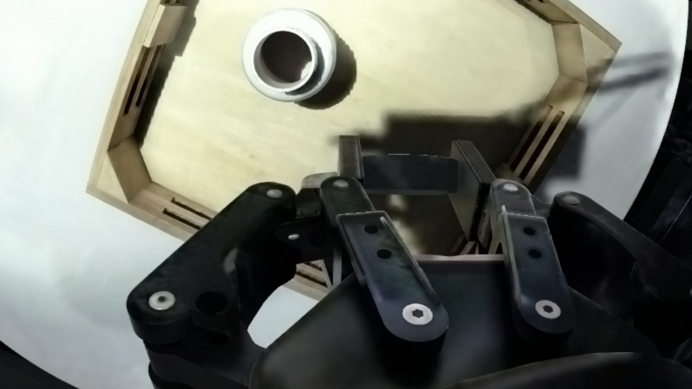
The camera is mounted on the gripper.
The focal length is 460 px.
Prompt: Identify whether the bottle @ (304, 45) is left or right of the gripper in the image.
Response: Left.

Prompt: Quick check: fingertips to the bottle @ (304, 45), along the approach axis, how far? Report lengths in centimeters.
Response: 17.2 centimetres.

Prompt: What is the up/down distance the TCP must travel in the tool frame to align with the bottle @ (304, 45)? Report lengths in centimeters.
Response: Up by 1.3 centimetres.

